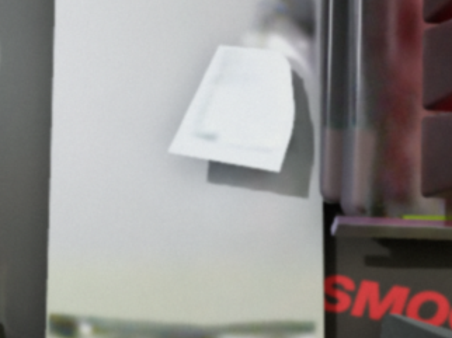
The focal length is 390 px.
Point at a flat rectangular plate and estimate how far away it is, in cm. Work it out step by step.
Position in the image: (200, 272)
Endpoints: (50, 171), (319, 171)
Apparent span = 319 - 50 = 269 px
True span ~ 7.4 cm
Depth = focal length * true span / apparent span = 390 * 7.4 / 269 = 10.7 cm
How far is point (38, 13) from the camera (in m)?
0.115
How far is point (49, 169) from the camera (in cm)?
11.2
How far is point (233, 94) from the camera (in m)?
0.100
